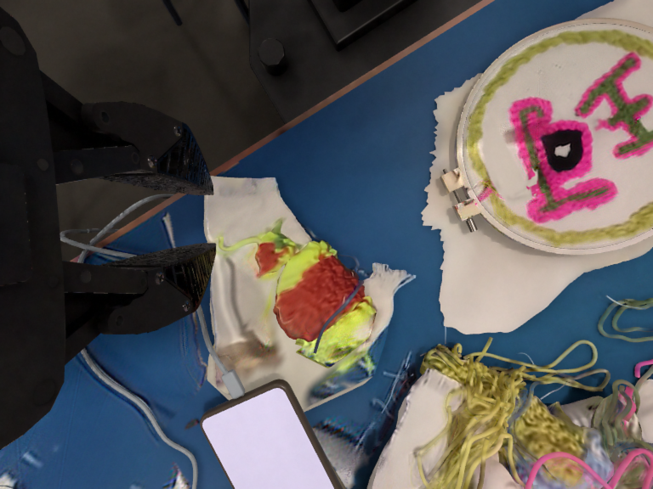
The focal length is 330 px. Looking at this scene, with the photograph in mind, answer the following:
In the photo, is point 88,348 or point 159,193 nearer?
point 88,348

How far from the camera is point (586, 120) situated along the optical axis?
8.60 inches

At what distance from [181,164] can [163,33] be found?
109.9cm

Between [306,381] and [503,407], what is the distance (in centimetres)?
14.2

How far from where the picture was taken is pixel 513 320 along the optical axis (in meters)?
0.255

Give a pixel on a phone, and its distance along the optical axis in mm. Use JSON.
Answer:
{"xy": [280, 450], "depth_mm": 242}

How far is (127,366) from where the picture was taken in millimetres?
281

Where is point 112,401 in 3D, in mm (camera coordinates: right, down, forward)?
(-184, 135, 285)

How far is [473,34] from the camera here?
9.48 inches

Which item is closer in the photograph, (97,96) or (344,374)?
(344,374)

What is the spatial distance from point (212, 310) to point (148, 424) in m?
0.119

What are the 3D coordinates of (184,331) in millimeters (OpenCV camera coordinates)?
(-117, 72, 275)

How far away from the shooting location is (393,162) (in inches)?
9.94

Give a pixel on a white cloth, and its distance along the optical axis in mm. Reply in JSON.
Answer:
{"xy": [401, 452], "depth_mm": 239}

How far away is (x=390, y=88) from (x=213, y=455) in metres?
0.332

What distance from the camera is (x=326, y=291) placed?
0.256 metres

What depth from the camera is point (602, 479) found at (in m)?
0.203

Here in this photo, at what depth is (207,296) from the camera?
27.1 centimetres

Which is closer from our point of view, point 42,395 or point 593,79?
point 42,395
